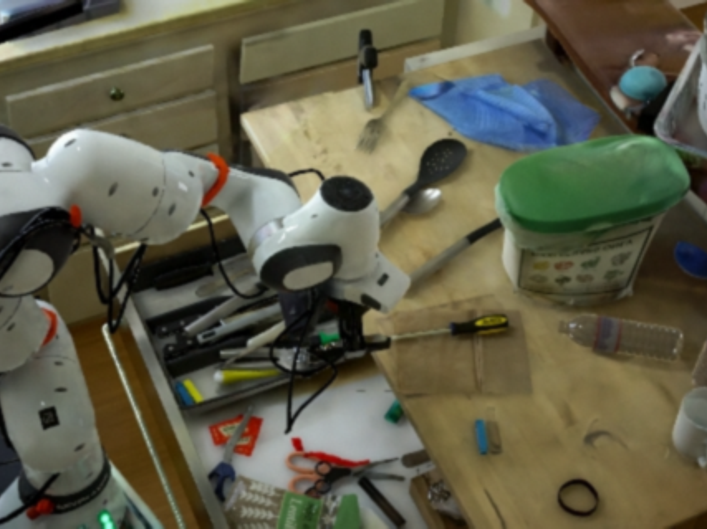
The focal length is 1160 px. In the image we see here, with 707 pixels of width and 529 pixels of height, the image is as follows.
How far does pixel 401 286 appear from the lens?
159.5 cm

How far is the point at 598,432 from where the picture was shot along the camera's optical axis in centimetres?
176.5

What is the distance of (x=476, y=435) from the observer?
5.760 feet

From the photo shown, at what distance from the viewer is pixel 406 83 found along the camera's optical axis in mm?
2288

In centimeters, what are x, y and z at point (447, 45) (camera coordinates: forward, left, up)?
(284.4, -23.1, 53.6)

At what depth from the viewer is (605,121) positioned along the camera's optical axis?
223.6cm

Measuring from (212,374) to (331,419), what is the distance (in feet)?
0.742

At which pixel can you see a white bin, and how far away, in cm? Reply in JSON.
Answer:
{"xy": [558, 194], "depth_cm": 177.6}

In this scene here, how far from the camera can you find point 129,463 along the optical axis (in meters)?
2.743

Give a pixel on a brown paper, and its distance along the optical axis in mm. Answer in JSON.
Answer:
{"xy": [452, 369], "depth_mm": 1833}

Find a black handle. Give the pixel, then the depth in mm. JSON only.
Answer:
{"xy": [366, 485], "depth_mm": 1891}

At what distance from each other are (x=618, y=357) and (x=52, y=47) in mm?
1282

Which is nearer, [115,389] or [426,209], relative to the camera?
[426,209]

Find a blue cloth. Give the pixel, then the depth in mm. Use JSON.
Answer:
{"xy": [547, 118], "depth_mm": 2219}

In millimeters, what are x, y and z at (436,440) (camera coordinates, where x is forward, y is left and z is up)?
(1748, -124, -265)

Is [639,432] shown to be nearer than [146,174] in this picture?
No

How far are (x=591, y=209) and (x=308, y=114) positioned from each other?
2.188 feet

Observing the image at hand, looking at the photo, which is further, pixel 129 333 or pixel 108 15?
pixel 108 15

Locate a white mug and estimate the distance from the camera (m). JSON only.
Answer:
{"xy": [701, 442], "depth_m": 1.677}

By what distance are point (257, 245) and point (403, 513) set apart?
1.974 ft

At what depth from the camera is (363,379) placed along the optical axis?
2.052 metres

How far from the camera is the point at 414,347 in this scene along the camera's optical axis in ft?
6.100
